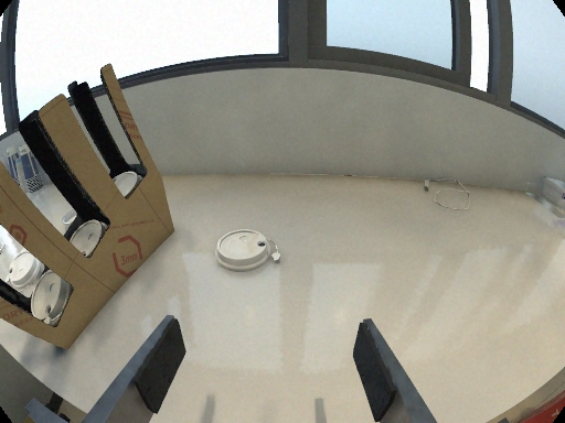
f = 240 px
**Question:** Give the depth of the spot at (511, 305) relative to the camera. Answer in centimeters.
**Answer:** 22.1

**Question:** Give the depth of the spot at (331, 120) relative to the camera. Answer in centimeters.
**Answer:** 59.8

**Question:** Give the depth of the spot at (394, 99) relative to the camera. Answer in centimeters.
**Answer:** 55.4

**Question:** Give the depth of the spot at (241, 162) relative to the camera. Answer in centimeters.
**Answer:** 66.7

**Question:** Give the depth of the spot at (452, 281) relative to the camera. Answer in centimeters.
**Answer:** 28.9

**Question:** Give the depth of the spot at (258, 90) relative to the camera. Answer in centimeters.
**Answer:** 56.6

